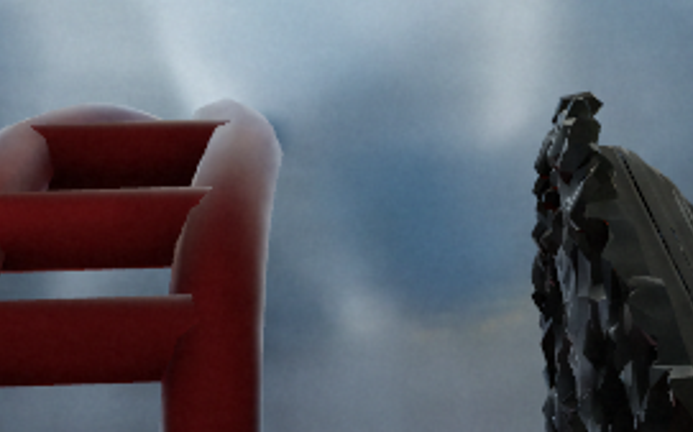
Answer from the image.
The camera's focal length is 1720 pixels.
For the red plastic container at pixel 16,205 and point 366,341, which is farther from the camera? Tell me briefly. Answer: Point 366,341 lies farther out.
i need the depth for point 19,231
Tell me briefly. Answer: Somewhere near 10.5 cm.
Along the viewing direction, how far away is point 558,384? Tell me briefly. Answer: Around 10.0 cm.
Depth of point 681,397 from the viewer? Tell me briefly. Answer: It's about 6.7 cm away.
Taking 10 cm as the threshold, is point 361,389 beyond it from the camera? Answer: yep
